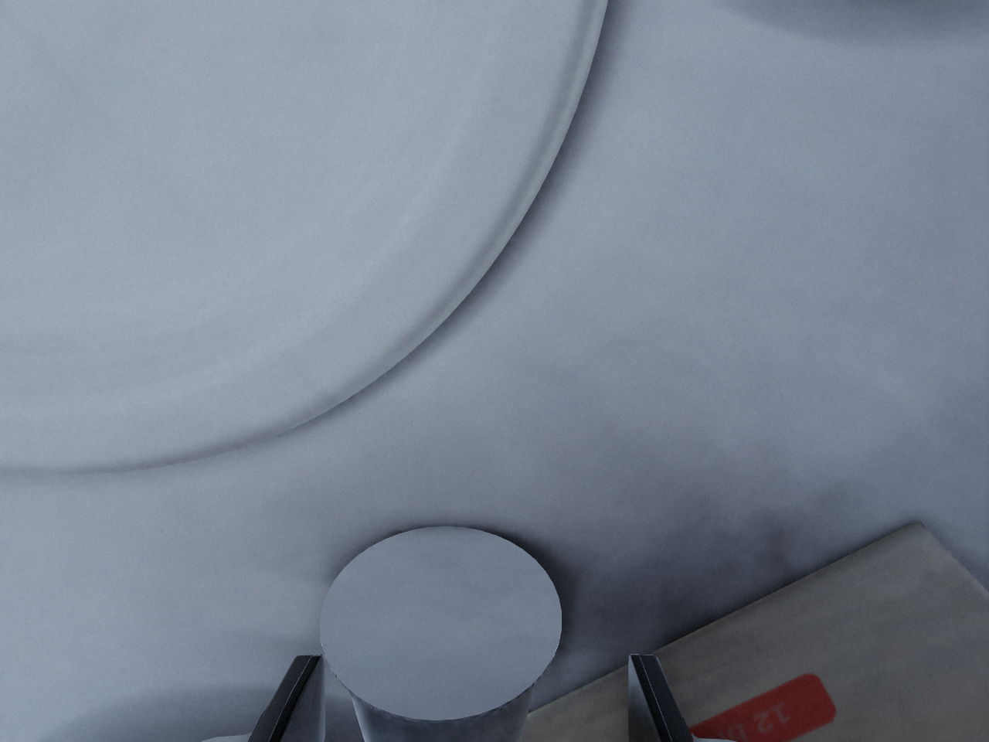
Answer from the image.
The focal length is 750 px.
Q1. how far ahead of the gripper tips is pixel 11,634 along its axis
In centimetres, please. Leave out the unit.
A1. 1.6

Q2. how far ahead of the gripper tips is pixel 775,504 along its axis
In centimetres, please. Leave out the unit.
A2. 1.1

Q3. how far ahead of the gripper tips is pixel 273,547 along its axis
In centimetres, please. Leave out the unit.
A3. 1.1

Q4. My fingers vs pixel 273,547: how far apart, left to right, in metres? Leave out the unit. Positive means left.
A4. 0.050

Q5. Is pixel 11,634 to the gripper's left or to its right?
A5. left

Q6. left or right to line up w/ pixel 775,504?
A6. right

